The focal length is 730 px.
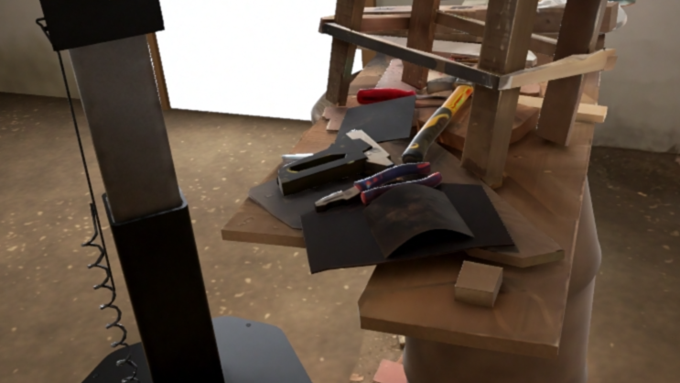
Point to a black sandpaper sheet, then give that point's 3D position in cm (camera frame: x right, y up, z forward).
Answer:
[393,213], at (6.5, -2.6, 88.3)

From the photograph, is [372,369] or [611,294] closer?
[372,369]

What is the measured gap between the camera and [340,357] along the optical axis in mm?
2078

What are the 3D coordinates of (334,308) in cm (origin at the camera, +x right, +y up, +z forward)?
(-1.7, -36.3, 227.2)

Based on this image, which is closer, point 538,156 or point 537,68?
point 537,68

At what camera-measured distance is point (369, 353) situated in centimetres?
208.5

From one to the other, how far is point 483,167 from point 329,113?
1.158 ft

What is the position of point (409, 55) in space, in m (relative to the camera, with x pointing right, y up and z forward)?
(0.099, 0.193, 1.032)

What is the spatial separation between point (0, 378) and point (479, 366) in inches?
57.54

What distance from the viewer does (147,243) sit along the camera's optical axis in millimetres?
1333

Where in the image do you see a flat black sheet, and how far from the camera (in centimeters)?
[323,230], 90.4 centimeters

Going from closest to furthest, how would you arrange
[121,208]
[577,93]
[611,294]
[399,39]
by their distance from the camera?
[577,93] < [121,208] < [399,39] < [611,294]

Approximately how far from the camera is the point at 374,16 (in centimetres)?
125.4

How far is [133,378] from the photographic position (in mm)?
1554

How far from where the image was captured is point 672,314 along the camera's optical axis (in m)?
2.128

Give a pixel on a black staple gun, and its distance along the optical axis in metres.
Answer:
(352, 154), 1.023 metres

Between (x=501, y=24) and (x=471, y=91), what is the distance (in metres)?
0.264

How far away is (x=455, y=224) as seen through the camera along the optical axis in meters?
0.859

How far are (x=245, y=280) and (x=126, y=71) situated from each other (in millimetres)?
1337

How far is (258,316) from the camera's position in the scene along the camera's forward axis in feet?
7.433

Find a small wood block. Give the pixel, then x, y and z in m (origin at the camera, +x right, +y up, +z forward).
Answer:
(475,289), at (0.146, -0.105, 0.791)
